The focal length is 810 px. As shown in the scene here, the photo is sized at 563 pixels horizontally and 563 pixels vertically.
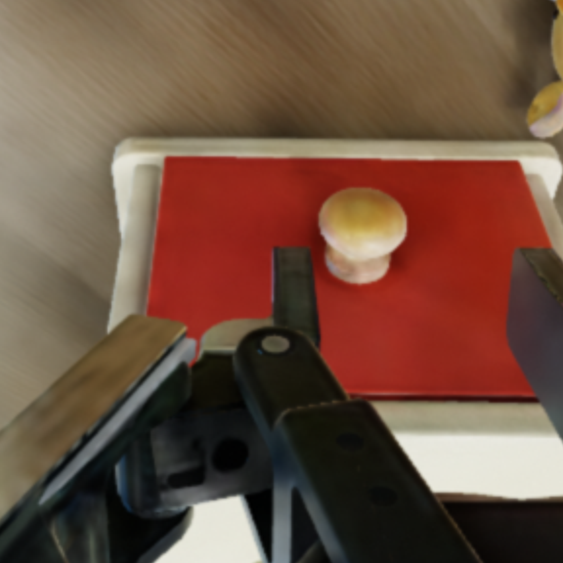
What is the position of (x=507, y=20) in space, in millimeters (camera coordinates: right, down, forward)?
(66, -77, 236)

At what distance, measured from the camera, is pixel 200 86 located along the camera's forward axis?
9.91 inches

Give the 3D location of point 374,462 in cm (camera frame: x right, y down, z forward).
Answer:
(1.0, 1.9, 9.1)

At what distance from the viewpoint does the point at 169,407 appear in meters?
0.112

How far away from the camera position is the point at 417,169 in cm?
26.0

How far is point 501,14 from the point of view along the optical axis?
234 millimetres

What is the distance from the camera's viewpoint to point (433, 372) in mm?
210

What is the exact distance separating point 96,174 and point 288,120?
7.1 cm

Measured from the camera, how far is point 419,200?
0.250 meters

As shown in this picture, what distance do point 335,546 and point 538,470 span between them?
0.455 feet

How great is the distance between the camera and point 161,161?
262 millimetres

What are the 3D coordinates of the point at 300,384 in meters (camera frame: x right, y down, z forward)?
(0.002, 0.013, 0.112)

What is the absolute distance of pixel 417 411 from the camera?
0.201 meters

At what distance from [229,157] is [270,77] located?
0.095ft

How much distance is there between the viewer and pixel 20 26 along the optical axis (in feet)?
0.764
